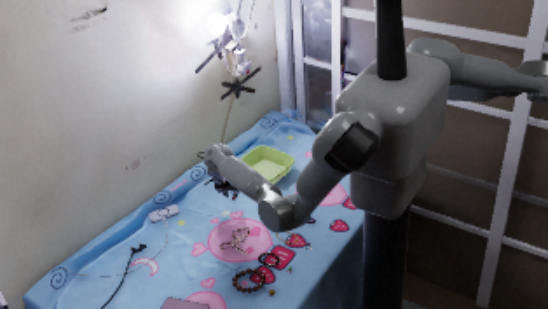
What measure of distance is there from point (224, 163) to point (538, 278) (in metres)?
1.386

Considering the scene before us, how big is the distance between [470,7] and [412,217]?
970 mm

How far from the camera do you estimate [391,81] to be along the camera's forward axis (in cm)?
140.8

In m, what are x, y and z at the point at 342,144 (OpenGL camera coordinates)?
(0.151, 0.023, -1.293)

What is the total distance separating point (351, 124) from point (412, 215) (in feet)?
4.344

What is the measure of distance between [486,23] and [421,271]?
4.011 feet

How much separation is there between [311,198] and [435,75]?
421 millimetres

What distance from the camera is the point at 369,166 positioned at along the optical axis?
4.692ft

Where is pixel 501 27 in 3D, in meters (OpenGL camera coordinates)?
(0.722, 0.404, -1.880)

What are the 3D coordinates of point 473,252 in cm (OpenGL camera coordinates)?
(81.9, -39.9, -244.6)

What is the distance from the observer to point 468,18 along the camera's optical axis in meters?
1.925

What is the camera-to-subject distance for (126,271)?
1.888 metres

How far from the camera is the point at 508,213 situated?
2.248 meters

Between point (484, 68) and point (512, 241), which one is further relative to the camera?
point (512, 241)

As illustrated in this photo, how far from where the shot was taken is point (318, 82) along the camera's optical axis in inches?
98.22

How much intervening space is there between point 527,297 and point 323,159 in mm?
1517

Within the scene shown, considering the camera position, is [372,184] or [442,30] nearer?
[372,184]

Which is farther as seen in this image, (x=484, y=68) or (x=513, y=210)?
(x=513, y=210)

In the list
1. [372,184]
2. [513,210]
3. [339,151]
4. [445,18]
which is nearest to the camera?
[339,151]

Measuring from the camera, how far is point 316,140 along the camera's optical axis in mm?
1339

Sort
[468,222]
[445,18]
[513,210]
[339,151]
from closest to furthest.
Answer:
1. [339,151]
2. [445,18]
3. [513,210]
4. [468,222]

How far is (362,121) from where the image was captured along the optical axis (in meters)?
1.320

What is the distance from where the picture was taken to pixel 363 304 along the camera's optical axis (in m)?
1.903
